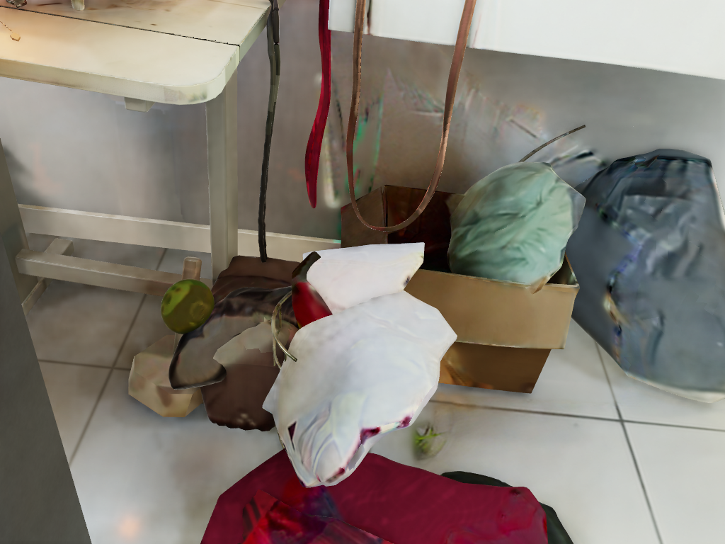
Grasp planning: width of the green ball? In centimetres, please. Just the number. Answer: 8.7
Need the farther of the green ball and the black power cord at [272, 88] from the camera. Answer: green ball
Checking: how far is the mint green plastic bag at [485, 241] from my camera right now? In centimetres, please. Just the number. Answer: 109.1
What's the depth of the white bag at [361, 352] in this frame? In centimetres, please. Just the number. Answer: 81.9
